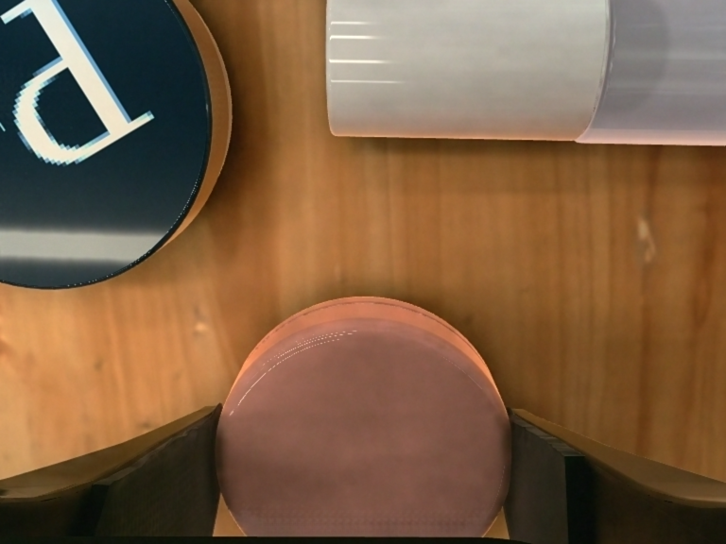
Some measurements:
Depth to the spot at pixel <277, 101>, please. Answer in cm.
about 14.4 centimetres
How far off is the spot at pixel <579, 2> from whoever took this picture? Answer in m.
about 0.110 metres
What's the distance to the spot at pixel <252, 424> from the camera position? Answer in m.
about 0.126 metres
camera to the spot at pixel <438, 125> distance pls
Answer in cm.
about 12.0 centimetres
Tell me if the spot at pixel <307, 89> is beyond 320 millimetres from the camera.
nope
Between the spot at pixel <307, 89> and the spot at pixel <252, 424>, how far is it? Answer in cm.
about 6.7 centimetres
